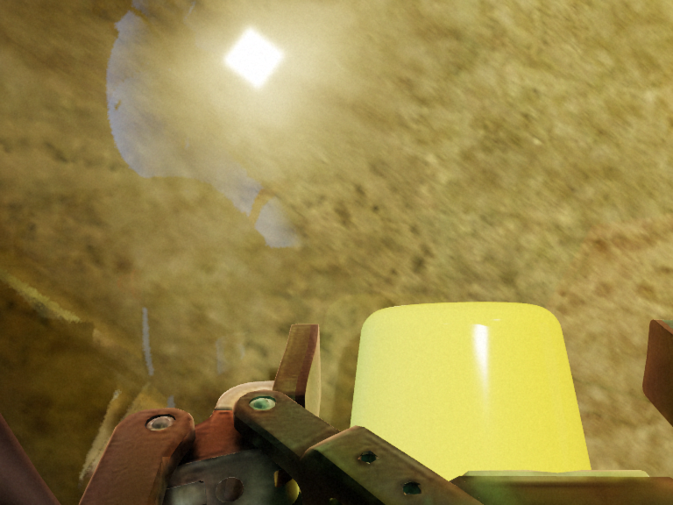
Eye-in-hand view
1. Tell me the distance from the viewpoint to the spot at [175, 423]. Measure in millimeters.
I'd estimate 107 millimeters.
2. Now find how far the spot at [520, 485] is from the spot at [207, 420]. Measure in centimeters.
Straight line: 6 centimeters.
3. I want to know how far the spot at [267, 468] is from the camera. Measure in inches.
4 inches from the camera.
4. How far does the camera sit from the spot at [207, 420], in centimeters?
It's roughly 12 centimeters from the lens.
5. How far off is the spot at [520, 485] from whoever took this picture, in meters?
I'd say 0.09 meters.
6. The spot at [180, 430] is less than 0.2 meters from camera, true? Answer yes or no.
Yes.
